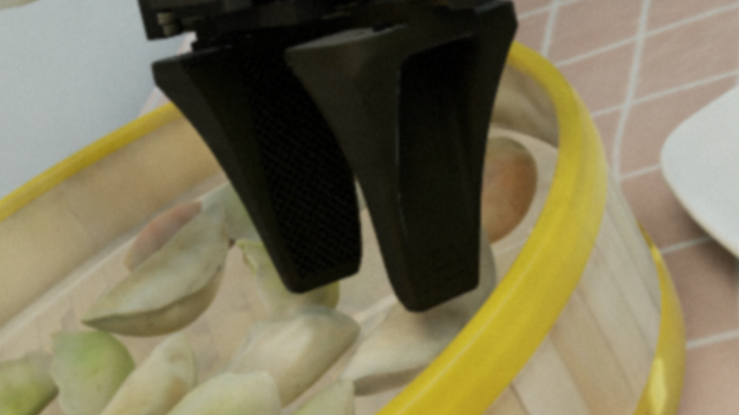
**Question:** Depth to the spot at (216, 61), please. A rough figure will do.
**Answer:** 48 cm

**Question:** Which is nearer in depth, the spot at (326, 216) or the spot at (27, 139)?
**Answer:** the spot at (326, 216)

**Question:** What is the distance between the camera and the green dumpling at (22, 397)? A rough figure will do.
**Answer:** 56 cm

